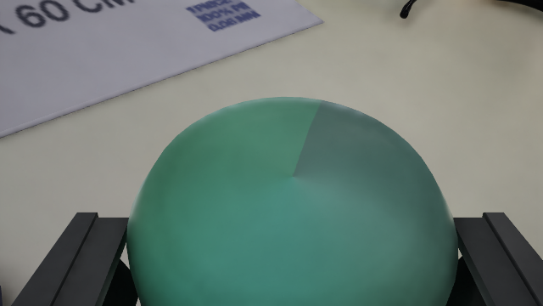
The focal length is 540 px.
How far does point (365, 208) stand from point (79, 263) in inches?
2.26

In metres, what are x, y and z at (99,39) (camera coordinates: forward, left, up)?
(0.432, 0.137, 0.090)

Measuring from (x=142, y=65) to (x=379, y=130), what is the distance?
1.079 feet

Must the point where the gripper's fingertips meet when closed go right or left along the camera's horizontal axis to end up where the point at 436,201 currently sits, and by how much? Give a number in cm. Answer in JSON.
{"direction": "right", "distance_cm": 2.9}

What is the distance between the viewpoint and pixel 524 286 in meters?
0.10

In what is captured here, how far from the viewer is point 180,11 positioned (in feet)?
1.58

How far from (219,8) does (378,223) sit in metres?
0.43

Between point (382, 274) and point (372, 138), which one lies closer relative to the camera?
point (382, 274)

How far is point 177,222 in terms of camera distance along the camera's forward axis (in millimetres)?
105

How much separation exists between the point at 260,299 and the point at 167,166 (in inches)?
1.45

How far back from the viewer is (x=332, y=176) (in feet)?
0.36

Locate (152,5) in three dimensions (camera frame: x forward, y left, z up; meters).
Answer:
(0.480, 0.106, 0.130)

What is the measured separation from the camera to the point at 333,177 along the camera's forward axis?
10.8cm

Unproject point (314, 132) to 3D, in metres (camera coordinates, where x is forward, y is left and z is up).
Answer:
(0.117, -0.009, 0.004)

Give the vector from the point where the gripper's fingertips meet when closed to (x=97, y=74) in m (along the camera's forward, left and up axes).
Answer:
(0.268, 0.134, 0.077)

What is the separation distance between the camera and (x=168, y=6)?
484 millimetres

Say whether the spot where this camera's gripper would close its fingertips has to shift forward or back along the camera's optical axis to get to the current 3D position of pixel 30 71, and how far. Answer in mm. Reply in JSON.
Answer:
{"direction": "forward", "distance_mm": 256}

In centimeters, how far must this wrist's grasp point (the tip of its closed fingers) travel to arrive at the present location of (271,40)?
36.5

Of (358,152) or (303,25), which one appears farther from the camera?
(303,25)

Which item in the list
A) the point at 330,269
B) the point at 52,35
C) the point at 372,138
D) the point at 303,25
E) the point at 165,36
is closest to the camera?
the point at 330,269

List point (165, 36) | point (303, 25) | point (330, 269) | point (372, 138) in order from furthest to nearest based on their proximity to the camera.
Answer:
point (303, 25), point (165, 36), point (372, 138), point (330, 269)

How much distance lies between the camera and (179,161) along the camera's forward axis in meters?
0.12

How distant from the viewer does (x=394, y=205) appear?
106mm

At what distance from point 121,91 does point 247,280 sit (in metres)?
0.33

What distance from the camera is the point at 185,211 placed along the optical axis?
0.348 ft

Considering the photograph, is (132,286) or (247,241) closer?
(247,241)

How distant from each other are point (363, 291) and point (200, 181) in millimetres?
38
